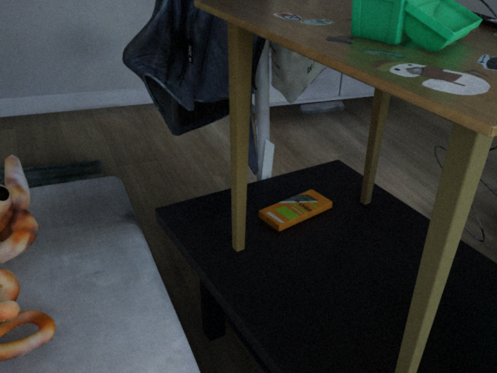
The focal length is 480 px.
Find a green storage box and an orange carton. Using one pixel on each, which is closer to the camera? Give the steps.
Green storage box: pixel (416, 10), depth ~ 62.7 cm
Orange carton: pixel (304, 202), depth ~ 125.6 cm
Depths: 62.7 < 125.6
Answer: green storage box
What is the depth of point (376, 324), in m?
0.936
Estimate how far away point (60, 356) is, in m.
0.798
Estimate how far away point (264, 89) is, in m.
1.251
